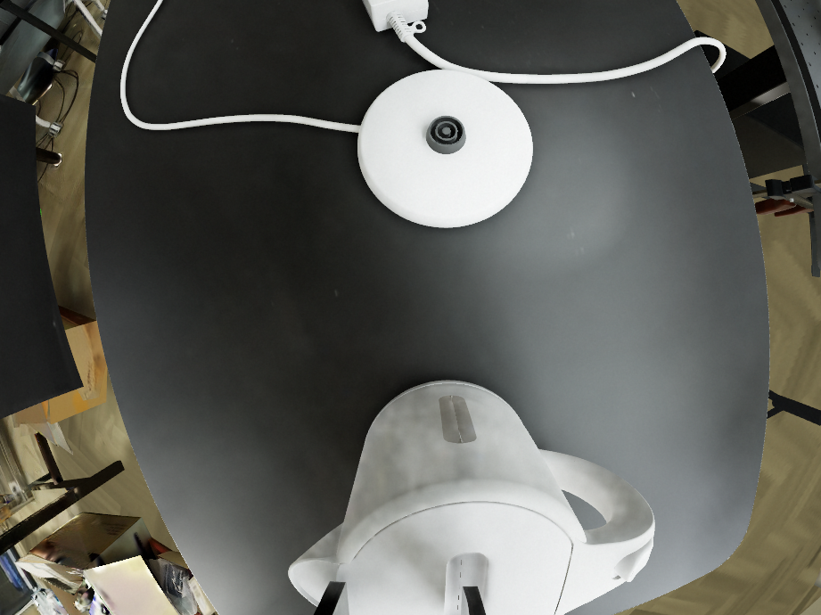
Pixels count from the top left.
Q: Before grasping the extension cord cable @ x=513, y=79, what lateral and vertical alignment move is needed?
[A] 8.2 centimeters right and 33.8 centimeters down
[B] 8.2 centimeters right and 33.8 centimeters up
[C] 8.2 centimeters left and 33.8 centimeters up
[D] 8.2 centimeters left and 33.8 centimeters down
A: [B] 8.2 centimeters right and 33.8 centimeters up
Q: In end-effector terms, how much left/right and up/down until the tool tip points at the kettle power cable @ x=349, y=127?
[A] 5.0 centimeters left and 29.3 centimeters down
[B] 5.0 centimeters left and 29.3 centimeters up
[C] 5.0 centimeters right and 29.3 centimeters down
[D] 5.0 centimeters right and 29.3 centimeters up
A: [B] 5.0 centimeters left and 29.3 centimeters up
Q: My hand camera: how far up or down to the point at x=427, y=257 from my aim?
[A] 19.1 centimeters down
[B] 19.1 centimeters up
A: [B] 19.1 centimeters up
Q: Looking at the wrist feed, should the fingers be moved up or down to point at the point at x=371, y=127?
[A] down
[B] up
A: [B] up
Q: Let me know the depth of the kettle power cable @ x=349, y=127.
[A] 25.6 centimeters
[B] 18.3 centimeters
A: [A] 25.6 centimeters
